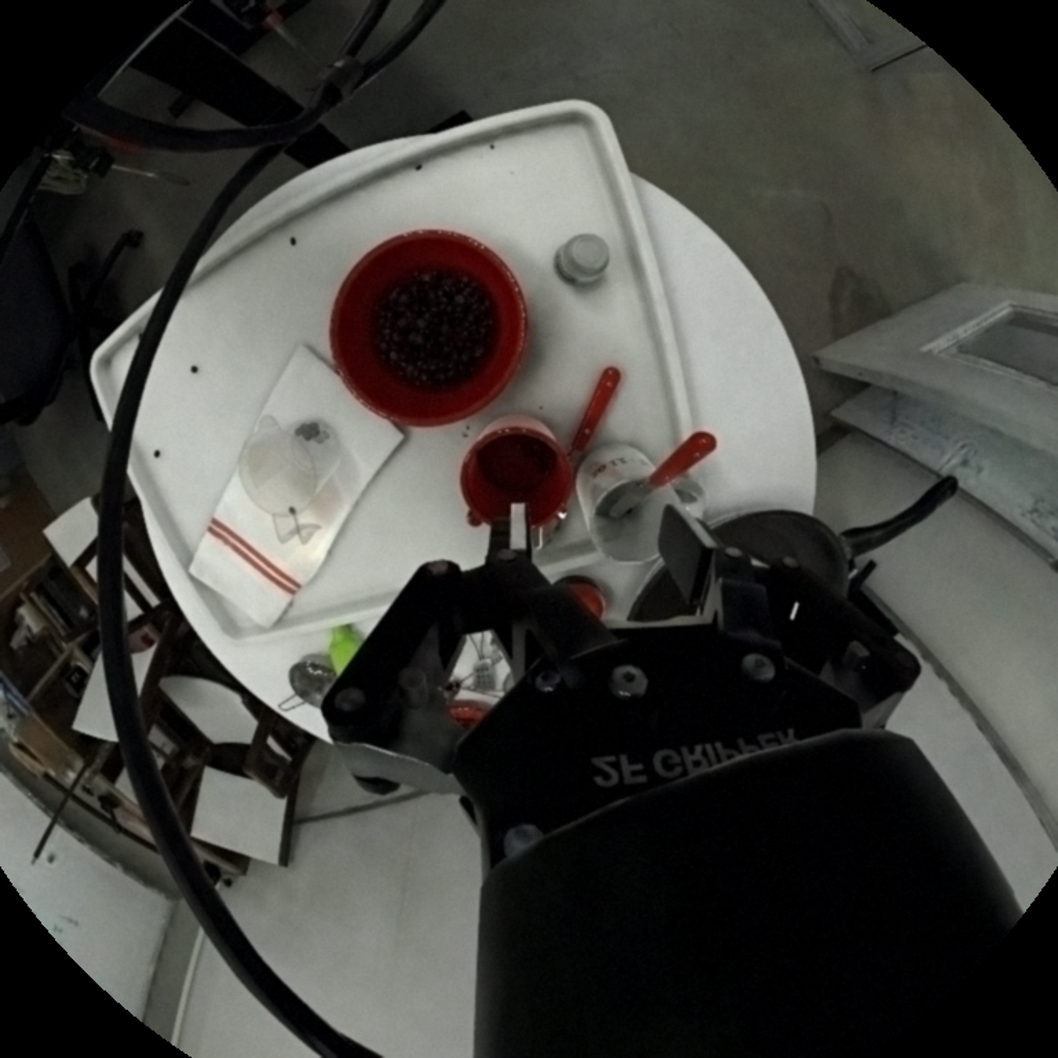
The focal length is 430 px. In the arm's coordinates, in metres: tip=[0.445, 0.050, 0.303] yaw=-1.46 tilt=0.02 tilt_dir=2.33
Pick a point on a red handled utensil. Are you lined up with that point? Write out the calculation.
Red handled utensil: at (707, 442)
Going straight down, the gripper lands at: (551, 404)
Gap right in the picture ~ 0.079 m
Gap up in the picture ~ 0.014 m (measured parallel to the ground, though from here the point appears below the landing spot)
Picture right, in the arm's axes = (cos(yaw), sin(yaw)) = (cos(-1.46), sin(-1.46)) = (0.111, -0.994)
Picture up, in the arm's axes = (-sin(yaw), cos(yaw)) = (0.994, 0.111)
Move = gap right * picture right + gap up * picture up = 0.079 * (0.111, -0.994) + 0.014 * (0.994, 0.111) = (0.023, -0.077) m
Target = tip + move = (0.445, 0.050) + (0.023, -0.077) = (0.468, -0.027) m
Distance to move = sqrt(0.023**2 + (-0.077)**2) = 0.080 m
Lined up (within 0.02 m)? 0.080 >= 0.02, so no
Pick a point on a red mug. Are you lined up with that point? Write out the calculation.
Red mug: at (492, 496)
Going straight down, the gripper lands at: (551, 404)
Gap right in the picture ~ -0.054 m
Gap up in the picture ~ -0.081 m
Picture right, in the arm's axes = (cos(yaw), sin(yaw)) = (cos(-1.46), sin(-1.46)) = (0.111, -0.994)
Picture up, in the arm's axes = (-sin(yaw), cos(yaw)) = (0.994, 0.111)
Move = gap right * picture right + gap up * picture up = -0.054 * (0.111, -0.994) + (-0.081) * (0.994, 0.111) = (-0.087, 0.045) m
Target = tip + move = (0.445, 0.050) + (-0.087, 0.045) = (0.358, 0.095) m
Distance to move = sqrt((-0.087)**2 + 0.045**2) = 0.098 m
Lined up (within 0.02 m)? 0.098 >= 0.02, so no
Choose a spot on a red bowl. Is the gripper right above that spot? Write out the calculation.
Red bowl: at (507, 307)
Going straight down, the gripper lands at: (551, 404)
Gap right in the picture ~ -0.041 m
Gap up in the picture ~ 0.089 m
Picture right, in the arm's axes = (cos(yaw), sin(yaw)) = (cos(-1.46), sin(-1.46)) = (0.111, -0.994)
Picture up, in the arm's axes = (-sin(yaw), cos(yaw)) = (0.994, 0.111)
Move = gap right * picture right + gap up * picture up = -0.041 * (0.111, -0.994) + 0.089 * (0.994, 0.111) = (0.084, 0.051) m
Target = tip + move = (0.445, 0.050) + (0.084, 0.051) = (0.529, 0.101) m
Distance to move = sqrt(0.084**2 + 0.051**2) = 0.098 m
Lined up (within 0.02 m)? 0.098 >= 0.02, so no
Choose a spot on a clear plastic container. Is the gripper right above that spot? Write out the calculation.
Clear plastic container: at (267, 456)
Going straight down, the gripper lands at: (551, 404)
Gap right in the picture ~ -0.276 m
Gap up in the picture ~ -0.034 m
Picture right, in the arm's axes = (cos(yaw), sin(yaw)) = (cos(-1.46), sin(-1.46)) = (0.111, -0.994)
Picture up, in the arm's axes = (-sin(yaw), cos(yaw)) = (0.994, 0.111)
Move = gap right * picture right + gap up * picture up = -0.276 * (0.111, -0.994) + (-0.034) * (0.994, 0.111) = (-0.064, 0.271) m
Target = tip + move = (0.445, 0.050) + (-0.064, 0.271) = (0.381, 0.321) m
Distance to move = sqrt((-0.064)**2 + 0.271**2) = 0.278 m
Lined up (within 0.02 m)? 0.278 >= 0.02, so no
